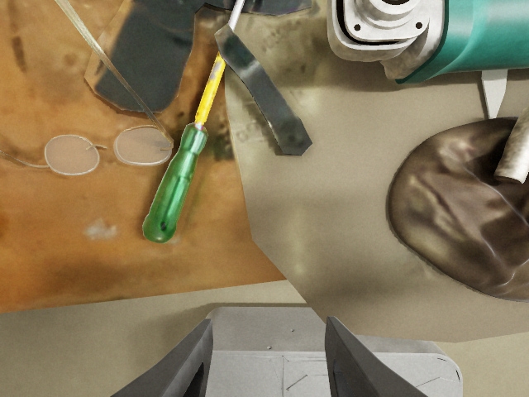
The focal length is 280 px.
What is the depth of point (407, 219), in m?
0.251
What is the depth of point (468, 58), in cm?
20.5
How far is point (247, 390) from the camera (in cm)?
49.1
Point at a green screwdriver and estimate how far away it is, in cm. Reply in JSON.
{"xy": [171, 187], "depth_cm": 24.0}
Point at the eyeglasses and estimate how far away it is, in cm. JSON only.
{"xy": [131, 145], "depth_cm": 26.5}
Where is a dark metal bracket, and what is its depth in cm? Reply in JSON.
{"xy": [231, 51], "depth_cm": 24.0}
